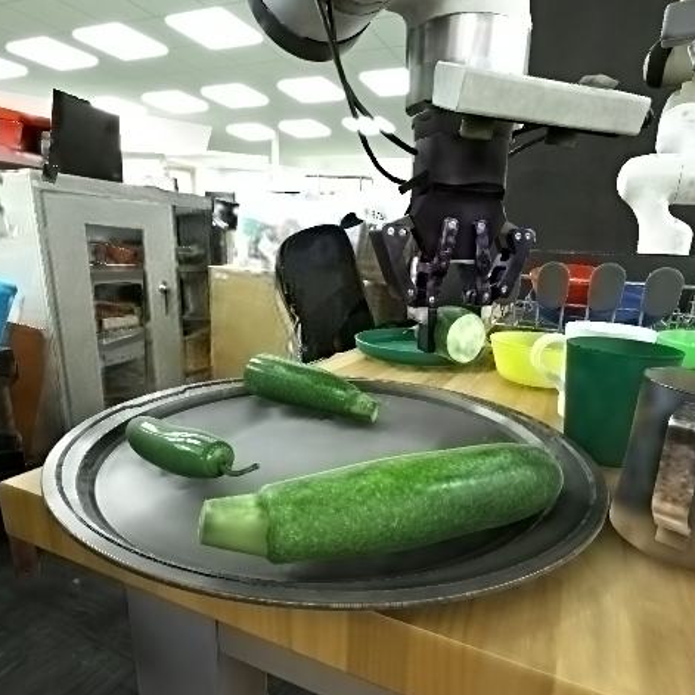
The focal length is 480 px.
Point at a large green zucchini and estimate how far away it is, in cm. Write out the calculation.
Location: (450, 505)
Edges: (199, 543), (562, 470)
Size in the image = sqrt((562 - 199)^2 + (543 - 470)^2) = 370 px
Actual size: about 17.6 cm
Distance from the camera = focal length * actual size / size in the image = 480 * 17.6 / 370 = 22.8 cm
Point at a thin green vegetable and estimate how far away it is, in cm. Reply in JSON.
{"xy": [216, 458], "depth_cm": 26.4}
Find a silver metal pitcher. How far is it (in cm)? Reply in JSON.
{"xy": [685, 512], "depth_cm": 19.8}
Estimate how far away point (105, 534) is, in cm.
21.0
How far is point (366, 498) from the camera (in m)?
0.201
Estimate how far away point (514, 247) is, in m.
0.388
